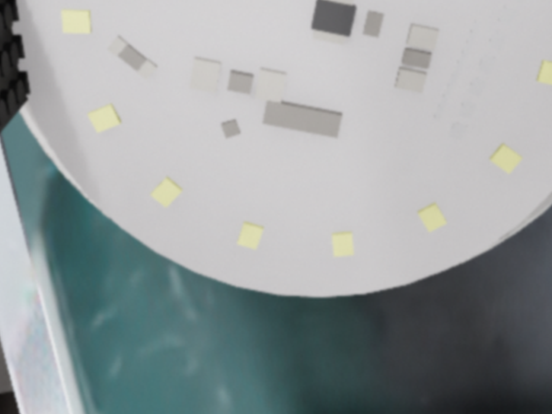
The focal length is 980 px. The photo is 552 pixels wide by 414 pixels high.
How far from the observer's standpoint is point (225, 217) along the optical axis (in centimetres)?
13.6

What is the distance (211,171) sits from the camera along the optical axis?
0.133 meters

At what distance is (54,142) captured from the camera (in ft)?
0.431

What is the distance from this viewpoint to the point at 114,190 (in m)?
0.134

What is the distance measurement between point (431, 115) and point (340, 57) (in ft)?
0.048

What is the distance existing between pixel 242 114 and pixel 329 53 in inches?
0.56

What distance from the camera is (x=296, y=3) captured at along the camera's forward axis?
0.403 feet

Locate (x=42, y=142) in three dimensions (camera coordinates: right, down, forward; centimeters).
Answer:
(-4.1, -1.1, 17.6)

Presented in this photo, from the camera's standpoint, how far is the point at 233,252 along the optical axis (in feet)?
0.452

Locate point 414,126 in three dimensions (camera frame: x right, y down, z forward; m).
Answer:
(0.018, -0.011, 0.129)

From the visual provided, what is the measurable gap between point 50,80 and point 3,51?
0.010 metres

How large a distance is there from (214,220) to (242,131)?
1.4 centimetres

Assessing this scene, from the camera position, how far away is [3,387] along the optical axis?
733mm

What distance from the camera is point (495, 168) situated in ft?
0.431

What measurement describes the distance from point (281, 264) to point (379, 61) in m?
0.032

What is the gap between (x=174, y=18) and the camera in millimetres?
124

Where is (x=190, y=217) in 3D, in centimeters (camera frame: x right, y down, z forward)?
(-1.2, 0.2, 13.6)

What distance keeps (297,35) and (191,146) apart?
0.021m
